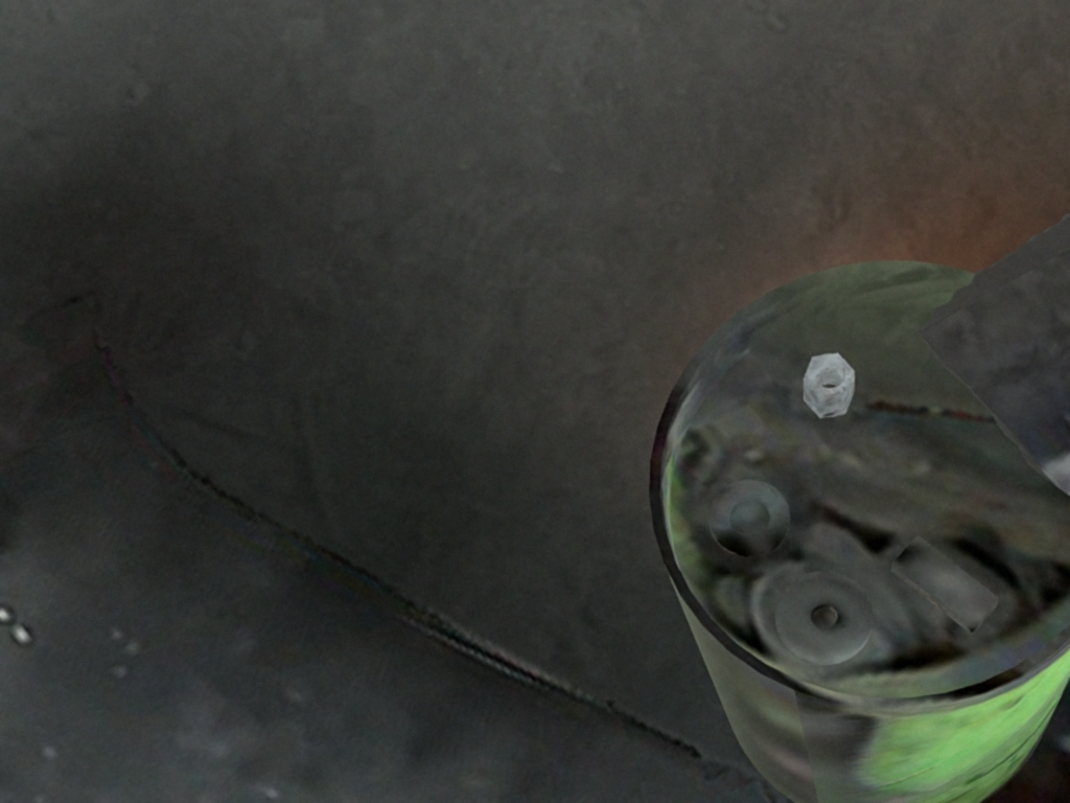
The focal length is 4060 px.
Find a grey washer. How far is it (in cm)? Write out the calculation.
Location: (808, 638)
Edge pixels: (775, 617), (872, 617)
Apparent span = 872 - 775 = 97 px
True span ≈ 5.2 cm
Depth = focal length · true span / apparent span = 4060 · 5.2 / 97 = 217.6 cm
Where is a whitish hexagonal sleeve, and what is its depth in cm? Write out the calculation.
Location: (829, 364)
Edge pixels: (803, 385), (854, 385)
Apparent span = 854 - 803 = 51 px
True span ≈ 2.9 cm
Depth = focal length · true span / apparent span = 4060 · 2.9 / 51 = 230.9 cm
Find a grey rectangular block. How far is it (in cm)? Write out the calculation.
Location: (944, 588)
Edge pixels: (902, 551), (987, 617)
Apparent span = √((987 - 902)² + (617 - 551)²) = 108 px
True span ≈ 5.7 cm
Depth = focal length · true span / apparent span = 4060 · 5.7 / 108 = 214.3 cm
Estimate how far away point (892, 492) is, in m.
2.193
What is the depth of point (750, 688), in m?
2.174
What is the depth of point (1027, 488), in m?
2.189
